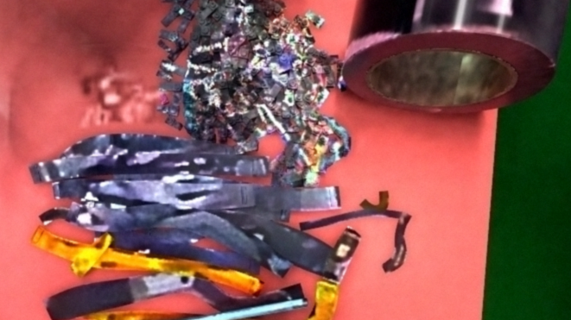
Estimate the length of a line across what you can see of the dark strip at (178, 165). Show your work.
True size ≈ 19.1 cm
Endpoints: (30, 170), (268, 163)
Apparent size = √((268 − 30)² + (170 − 163)²) = 238 px
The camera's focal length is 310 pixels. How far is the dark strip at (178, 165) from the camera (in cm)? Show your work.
Depth = focal length × true size ÷ apparent size = 310 × 19.1 ÷ 238 = 24.9 cm
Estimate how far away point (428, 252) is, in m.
0.249
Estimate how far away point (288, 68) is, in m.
0.240
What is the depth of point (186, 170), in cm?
24.4
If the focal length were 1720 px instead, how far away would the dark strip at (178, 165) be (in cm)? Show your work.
Depth = focal length × true size ÷ apparent size = 1720 × 19.1 ÷ 238 = 138.0 cm
